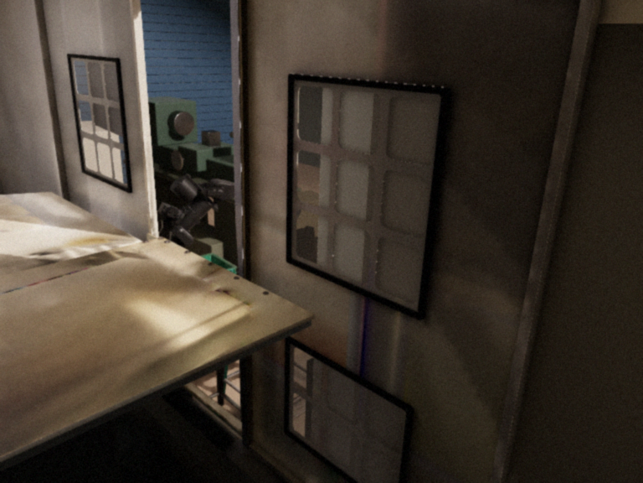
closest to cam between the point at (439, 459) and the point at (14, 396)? The point at (14, 396).
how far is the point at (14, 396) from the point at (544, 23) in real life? Approximately 0.767 m.
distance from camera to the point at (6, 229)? Approximately 1.347 m.
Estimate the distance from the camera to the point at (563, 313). Approximately 0.634 m.
